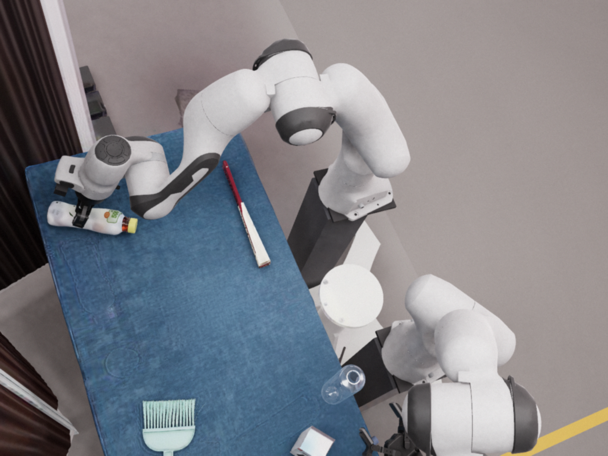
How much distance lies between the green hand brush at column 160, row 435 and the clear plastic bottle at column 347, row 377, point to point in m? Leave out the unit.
0.5

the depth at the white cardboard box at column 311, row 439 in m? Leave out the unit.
1.3

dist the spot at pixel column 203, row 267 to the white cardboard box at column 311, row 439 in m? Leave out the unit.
0.5

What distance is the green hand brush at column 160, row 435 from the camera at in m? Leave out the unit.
1.4

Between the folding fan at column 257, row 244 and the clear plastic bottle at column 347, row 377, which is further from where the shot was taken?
folding fan

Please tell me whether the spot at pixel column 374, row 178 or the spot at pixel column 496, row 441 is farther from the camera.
spot at pixel column 374, row 178

